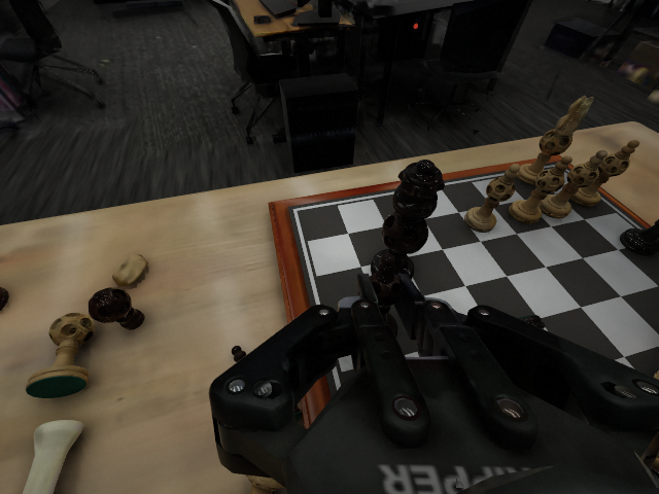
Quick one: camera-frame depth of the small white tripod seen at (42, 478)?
~15 centimetres
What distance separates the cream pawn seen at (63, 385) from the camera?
~19 centimetres
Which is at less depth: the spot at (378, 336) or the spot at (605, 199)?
The spot at (378, 336)
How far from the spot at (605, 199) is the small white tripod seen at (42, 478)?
~51 centimetres
